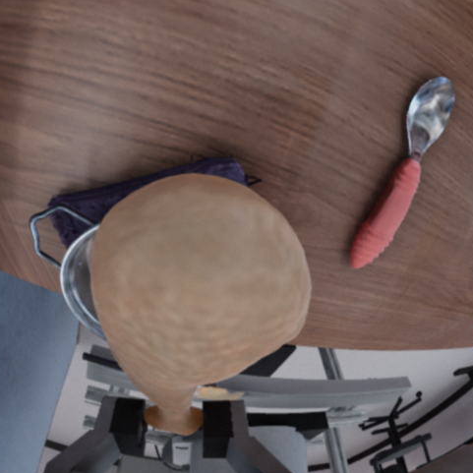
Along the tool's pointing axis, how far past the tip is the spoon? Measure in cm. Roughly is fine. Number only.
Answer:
7
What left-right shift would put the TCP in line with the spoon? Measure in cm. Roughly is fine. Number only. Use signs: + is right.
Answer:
+12
